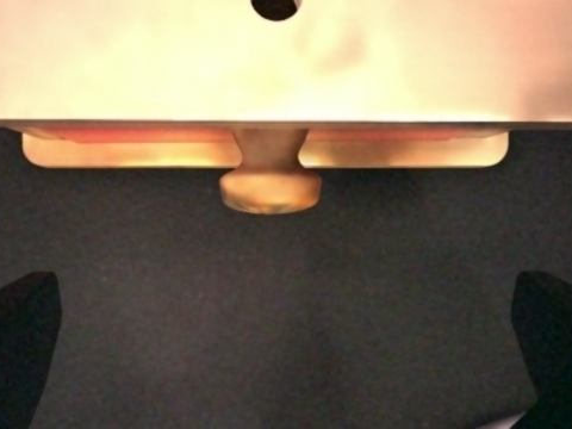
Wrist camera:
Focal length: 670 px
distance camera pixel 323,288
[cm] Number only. 22
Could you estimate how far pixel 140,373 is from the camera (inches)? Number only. 8
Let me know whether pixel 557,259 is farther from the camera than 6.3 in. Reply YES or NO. YES.
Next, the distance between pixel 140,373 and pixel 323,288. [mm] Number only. 64
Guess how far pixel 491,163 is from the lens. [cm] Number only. 21
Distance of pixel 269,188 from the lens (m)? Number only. 0.15
